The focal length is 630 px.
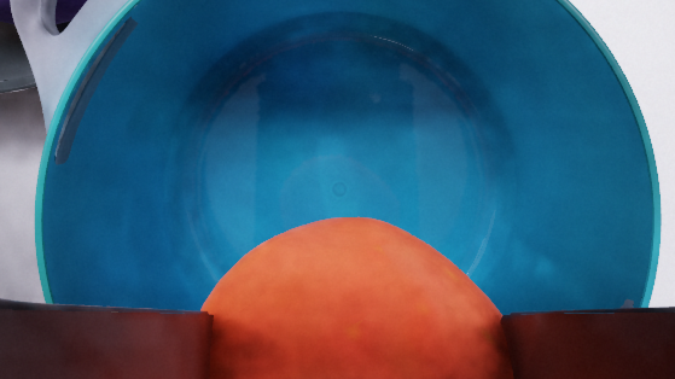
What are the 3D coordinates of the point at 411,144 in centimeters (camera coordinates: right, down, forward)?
(2.2, -1.4, 19.1)

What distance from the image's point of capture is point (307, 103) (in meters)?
0.19

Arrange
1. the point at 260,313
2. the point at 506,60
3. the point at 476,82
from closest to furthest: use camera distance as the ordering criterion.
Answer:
1. the point at 260,313
2. the point at 506,60
3. the point at 476,82

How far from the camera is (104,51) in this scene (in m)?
0.11

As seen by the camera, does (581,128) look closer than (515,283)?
Yes

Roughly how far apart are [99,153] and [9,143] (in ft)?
0.25

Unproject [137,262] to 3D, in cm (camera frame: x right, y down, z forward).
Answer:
(-5.0, 1.8, 15.8)

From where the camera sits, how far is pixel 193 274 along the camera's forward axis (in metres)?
0.19

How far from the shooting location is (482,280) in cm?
19.1

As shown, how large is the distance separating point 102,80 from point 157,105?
0.04m

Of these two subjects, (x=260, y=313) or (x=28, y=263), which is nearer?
(x=260, y=313)

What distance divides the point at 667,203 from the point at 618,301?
0.293 ft

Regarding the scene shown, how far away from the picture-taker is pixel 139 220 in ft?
0.54

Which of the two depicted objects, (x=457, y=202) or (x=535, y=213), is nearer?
(x=535, y=213)

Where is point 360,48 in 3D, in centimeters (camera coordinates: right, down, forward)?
(0.7, -4.2, 18.8)

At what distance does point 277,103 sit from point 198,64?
2.9 centimetres

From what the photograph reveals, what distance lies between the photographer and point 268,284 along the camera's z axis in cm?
8.6

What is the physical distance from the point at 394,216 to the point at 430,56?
0.161 feet

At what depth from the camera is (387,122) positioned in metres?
0.19

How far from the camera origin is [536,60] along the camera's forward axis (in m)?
0.14

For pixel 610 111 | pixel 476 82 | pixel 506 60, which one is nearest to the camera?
pixel 610 111

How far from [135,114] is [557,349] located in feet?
0.36

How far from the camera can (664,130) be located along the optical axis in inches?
7.71
